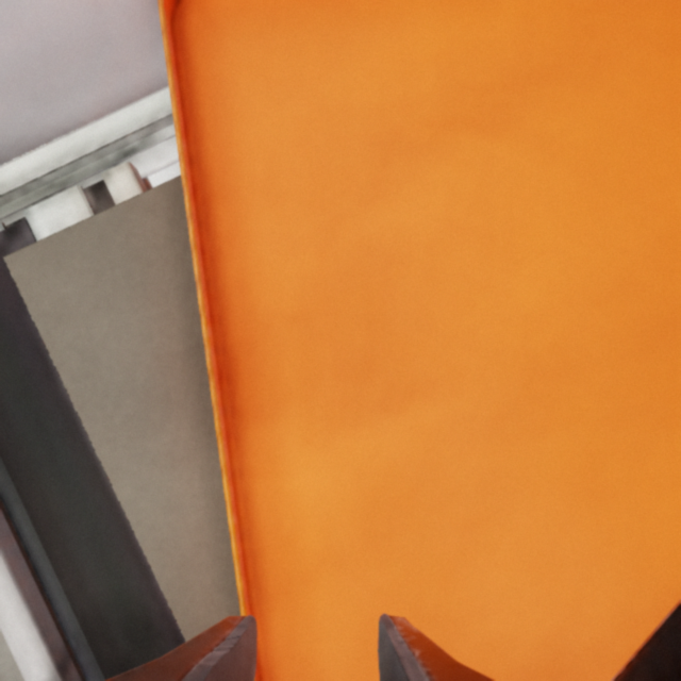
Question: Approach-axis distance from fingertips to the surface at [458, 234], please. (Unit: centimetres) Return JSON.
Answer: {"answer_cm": 11.2}

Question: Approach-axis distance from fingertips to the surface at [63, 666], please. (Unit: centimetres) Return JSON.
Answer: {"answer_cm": 4.4}

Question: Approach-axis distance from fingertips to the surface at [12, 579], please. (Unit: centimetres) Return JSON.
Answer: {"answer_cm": 5.5}

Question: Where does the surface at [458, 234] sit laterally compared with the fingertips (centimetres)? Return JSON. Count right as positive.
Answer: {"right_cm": 4.3}

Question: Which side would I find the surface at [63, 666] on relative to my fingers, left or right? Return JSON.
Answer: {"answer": "left"}

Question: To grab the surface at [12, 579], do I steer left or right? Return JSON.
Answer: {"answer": "left"}

